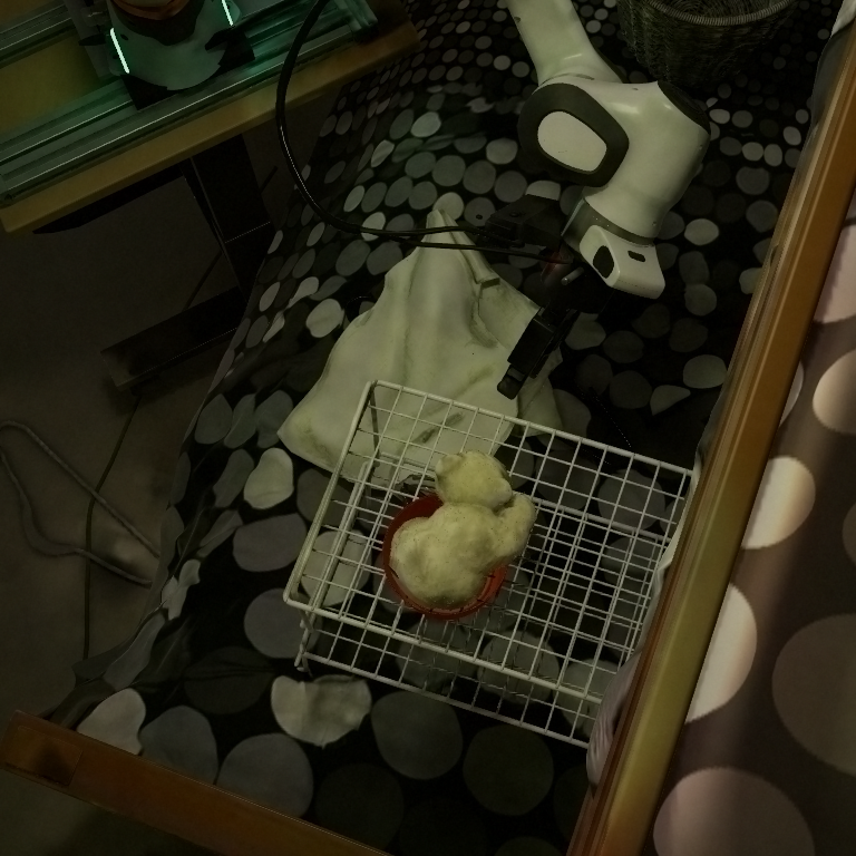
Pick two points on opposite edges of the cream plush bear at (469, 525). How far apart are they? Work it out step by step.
Real span ≈ 14.7 cm
Opposite edges: (421, 605), (505, 468)
Span in the image = √((505 - 421)² + (605 - 468)²) = 161 px
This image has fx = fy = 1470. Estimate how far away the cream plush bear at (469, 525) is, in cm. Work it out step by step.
Distance from the camera = focal length × real span / span in the image = 1470 × 14.7 / 161 = 134.2 cm
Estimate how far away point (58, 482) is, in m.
2.64
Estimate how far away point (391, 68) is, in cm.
210.8
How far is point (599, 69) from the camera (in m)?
1.49
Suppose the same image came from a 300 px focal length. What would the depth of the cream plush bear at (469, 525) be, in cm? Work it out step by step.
Distance from the camera = focal length × real span / span in the image = 300 × 14.7 / 161 = 27.4 cm
